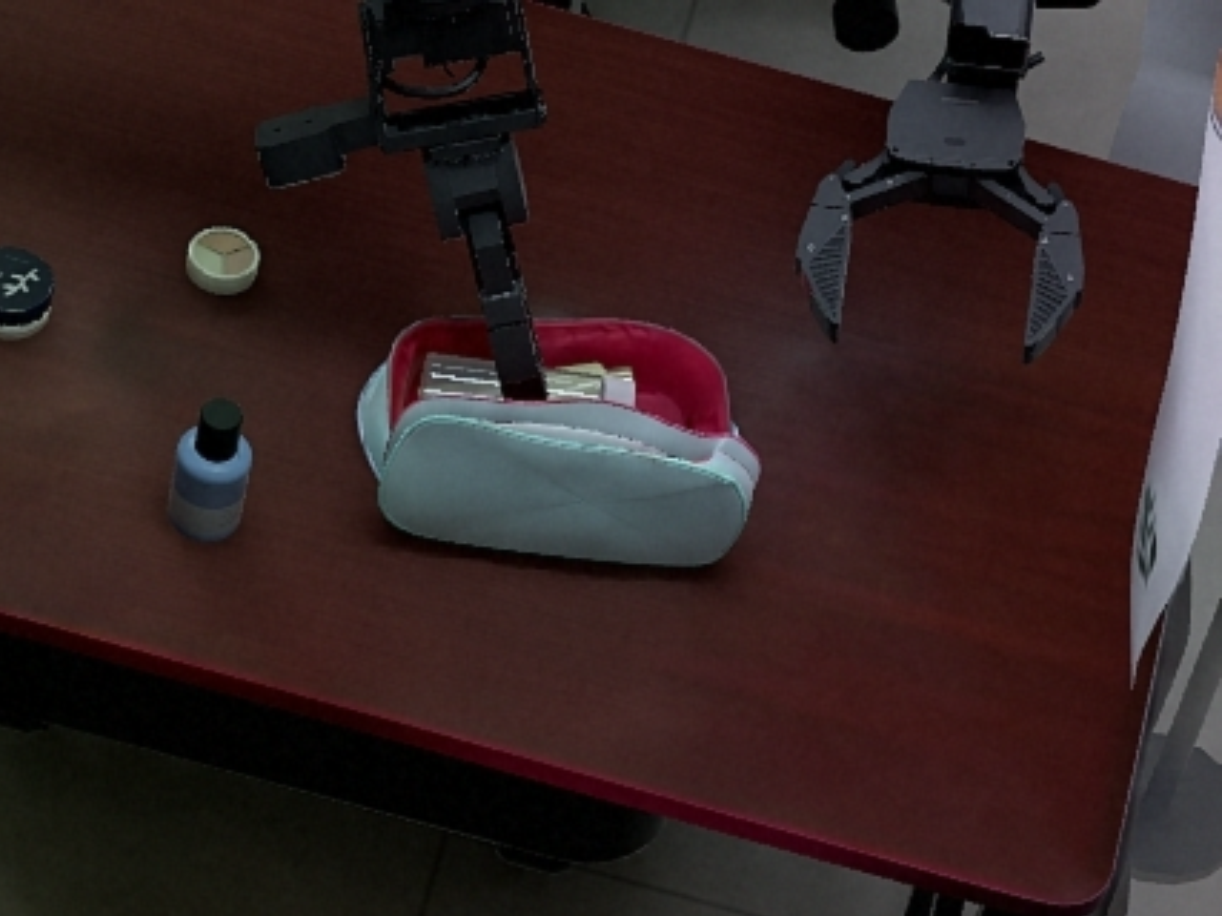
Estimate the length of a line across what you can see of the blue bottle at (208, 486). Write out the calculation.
Physical span ≈ 4.5 cm
Endpoints: (171, 479), (245, 493)
Span in pixels = sqrt((245 - 171)^2 + (493 - 479)^2) = 75 px
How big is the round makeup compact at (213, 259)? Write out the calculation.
Physical span ≈ 4.4 cm
Endpoints: (189, 254), (257, 268)
Span in pixels = sqrt((257 - 189)^2 + (268 - 254)^2) = 69 px
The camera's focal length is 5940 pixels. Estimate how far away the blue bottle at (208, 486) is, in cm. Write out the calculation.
Depth = focal length * physical span / span in pixels = 5940 * 4.5 / 75 = 356.4 cm
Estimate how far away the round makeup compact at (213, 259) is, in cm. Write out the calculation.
Depth = focal length * physical span / span in pixels = 5940 * 4.4 / 69 = 378.8 cm
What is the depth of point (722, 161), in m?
3.879
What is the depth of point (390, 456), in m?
3.550
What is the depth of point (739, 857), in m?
4.457
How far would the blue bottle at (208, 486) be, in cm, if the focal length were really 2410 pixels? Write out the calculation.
Depth = focal length * physical span / span in pixels = 2410 * 4.5 / 75 = 144.6 cm
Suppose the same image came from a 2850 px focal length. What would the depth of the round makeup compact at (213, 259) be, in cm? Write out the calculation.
Depth = focal length * physical span / span in pixels = 2850 * 4.4 / 69 = 181.7 cm
